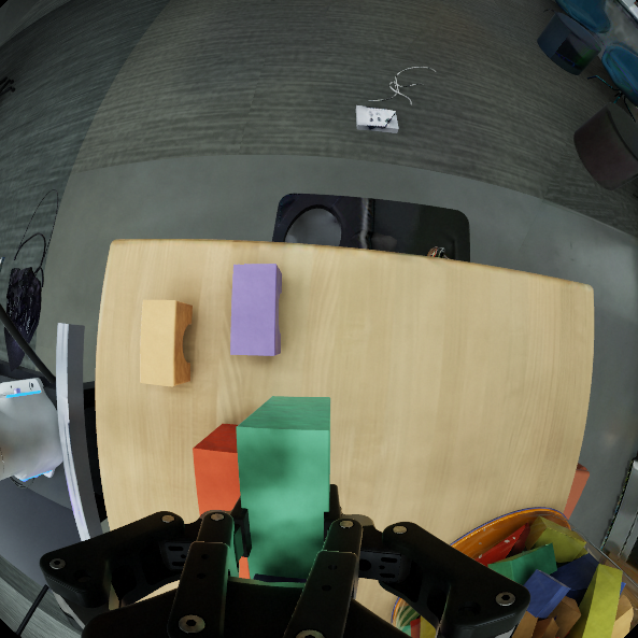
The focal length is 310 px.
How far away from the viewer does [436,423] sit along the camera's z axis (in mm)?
272

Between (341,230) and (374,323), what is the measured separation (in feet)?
1.823

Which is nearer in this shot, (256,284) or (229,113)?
(256,284)

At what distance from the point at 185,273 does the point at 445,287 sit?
258 millimetres

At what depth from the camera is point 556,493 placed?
263 millimetres

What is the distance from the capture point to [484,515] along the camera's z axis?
26.3 centimetres

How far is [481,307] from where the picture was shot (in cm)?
28.0

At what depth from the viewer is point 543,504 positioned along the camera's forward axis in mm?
262

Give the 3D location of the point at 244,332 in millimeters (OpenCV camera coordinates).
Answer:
(-60, 11, 240)

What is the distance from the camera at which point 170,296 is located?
0.921 feet

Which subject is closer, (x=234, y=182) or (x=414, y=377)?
(x=414, y=377)

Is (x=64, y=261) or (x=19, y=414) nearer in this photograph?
(x=19, y=414)

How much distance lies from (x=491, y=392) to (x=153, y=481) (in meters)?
0.371

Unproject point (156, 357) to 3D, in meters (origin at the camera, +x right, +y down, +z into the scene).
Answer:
(-0.141, 0.034, 0.238)

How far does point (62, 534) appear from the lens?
0.357 metres

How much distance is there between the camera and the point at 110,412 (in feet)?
0.892

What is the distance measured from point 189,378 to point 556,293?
41.0 centimetres
